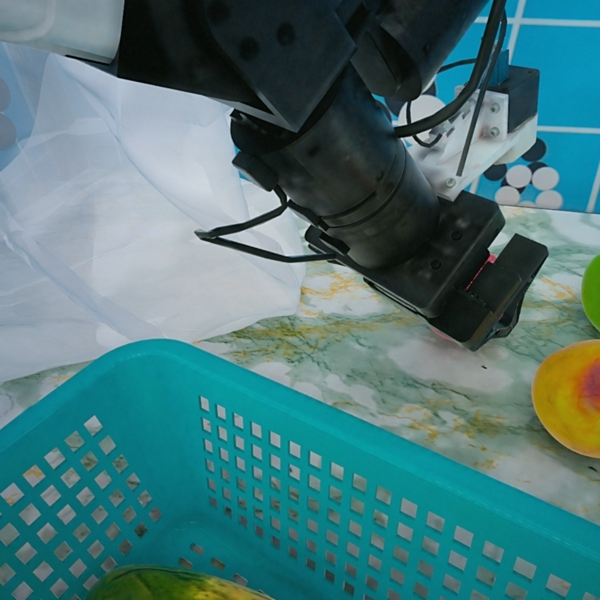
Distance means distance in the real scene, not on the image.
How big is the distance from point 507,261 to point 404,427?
12.6cm

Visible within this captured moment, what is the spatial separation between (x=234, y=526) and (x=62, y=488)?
0.297 feet

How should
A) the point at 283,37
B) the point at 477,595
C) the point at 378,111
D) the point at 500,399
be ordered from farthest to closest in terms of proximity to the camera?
the point at 500,399 → the point at 477,595 → the point at 378,111 → the point at 283,37

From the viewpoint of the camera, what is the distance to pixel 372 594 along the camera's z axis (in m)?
0.227

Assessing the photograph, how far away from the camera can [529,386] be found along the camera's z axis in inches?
13.54

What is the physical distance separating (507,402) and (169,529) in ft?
0.729

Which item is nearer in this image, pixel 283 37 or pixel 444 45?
pixel 283 37

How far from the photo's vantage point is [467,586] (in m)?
0.192

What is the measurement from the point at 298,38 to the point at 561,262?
36.9 centimetres

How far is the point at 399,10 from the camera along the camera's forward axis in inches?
7.79

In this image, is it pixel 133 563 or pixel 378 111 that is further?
pixel 133 563

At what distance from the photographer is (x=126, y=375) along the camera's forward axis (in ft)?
0.827

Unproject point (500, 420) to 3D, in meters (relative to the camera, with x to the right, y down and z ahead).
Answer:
(0.126, 0.076, 0.325)

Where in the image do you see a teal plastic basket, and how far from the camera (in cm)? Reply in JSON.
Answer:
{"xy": [144, 381], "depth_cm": 25.6}

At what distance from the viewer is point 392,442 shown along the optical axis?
0.641 ft

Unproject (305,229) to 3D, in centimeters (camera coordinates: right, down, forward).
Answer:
(0.6, -7.4, 53.7)

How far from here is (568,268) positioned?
43.8cm

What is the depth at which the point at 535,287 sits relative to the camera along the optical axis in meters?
0.424
